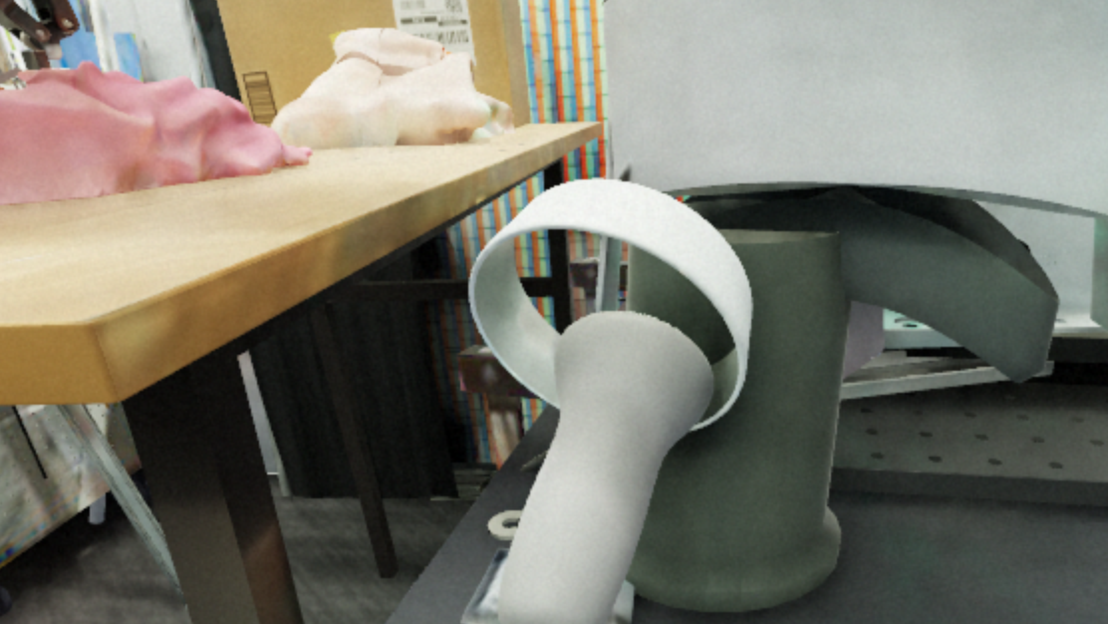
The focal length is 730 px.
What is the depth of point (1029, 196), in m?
0.202
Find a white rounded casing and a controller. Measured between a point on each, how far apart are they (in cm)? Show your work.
White rounded casing: pixel (1043, 6), depth ≈ 18.5 cm
Controller: pixel (622, 387), depth ≈ 20.1 cm
Offset across the image ≈ 14.4 cm
Depth offset = 20.1 - 18.5 = 1.6 cm
Straight-line distance = √(offset across the image² + depth offset²) = √(14.4² + 1.6²) = 14.5 cm
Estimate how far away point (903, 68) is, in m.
0.198
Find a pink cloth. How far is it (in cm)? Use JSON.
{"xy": [206, 136], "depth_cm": 50.2}
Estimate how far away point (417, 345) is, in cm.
163.6
